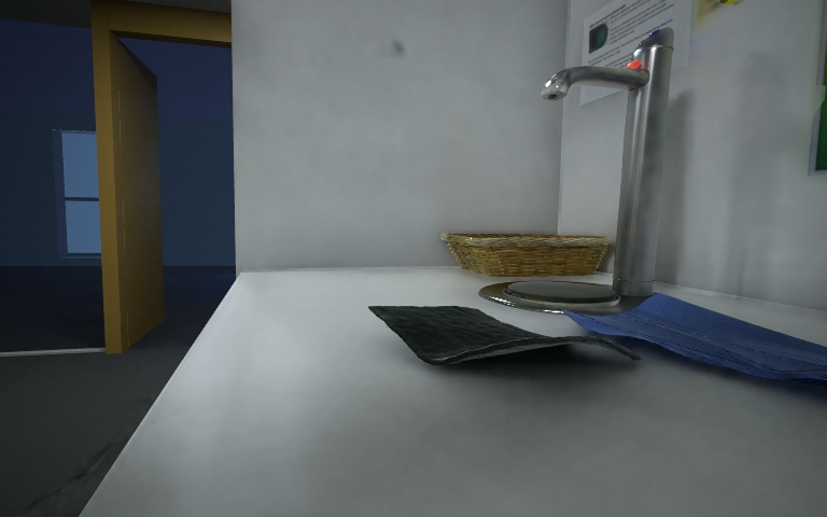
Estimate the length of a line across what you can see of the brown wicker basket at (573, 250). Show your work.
Real size ≈ 23.7 cm
Opposite edges: (453, 255), (602, 255)
Size in pixels = 602 - 453 = 149 px
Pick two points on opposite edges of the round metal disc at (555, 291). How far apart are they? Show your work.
Real size ≈ 11.3 cm
Opposite edges: (508, 288), (615, 295)
Size in pixels = √((615 - 508)² + (295 - 288)²) = 107 px
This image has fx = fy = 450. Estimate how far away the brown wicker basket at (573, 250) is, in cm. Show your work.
Distance from the camera = focal length · real size / size in pixels = 450 · 23.7 / 149 = 71.6 cm
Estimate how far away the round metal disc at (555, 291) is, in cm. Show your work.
Distance from the camera = focal length · real size / size in pixels = 450 · 11.3 / 107 = 47.5 cm
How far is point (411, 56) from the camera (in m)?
0.76
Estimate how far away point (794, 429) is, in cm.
20.0
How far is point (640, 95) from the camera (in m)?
0.52
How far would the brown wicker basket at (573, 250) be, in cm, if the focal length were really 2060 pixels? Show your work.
Distance from the camera = focal length · real size / size in pixels = 2060 · 23.7 / 149 = 327.7 cm
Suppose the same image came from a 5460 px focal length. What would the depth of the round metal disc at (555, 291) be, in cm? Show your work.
Distance from the camera = focal length · real size / size in pixels = 5460 · 11.3 / 107 = 576.6 cm
